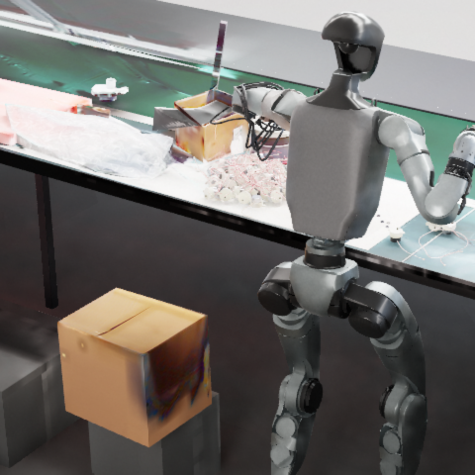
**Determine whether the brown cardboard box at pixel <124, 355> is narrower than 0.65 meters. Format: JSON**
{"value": true}

